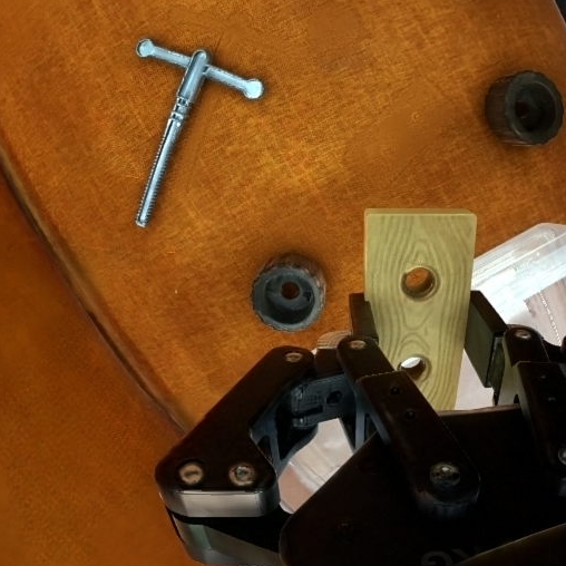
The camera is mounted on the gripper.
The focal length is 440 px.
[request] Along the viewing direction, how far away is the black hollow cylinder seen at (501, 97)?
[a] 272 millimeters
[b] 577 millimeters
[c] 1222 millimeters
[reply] a
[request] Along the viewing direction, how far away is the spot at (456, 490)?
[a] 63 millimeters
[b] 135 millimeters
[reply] a
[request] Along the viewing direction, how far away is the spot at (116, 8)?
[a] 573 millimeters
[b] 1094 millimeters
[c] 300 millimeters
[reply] c
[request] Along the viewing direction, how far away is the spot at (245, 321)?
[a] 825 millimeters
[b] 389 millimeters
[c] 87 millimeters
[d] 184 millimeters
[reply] b
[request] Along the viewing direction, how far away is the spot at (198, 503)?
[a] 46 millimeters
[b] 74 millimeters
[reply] b
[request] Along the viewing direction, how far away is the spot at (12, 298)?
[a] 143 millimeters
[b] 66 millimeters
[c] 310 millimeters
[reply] c
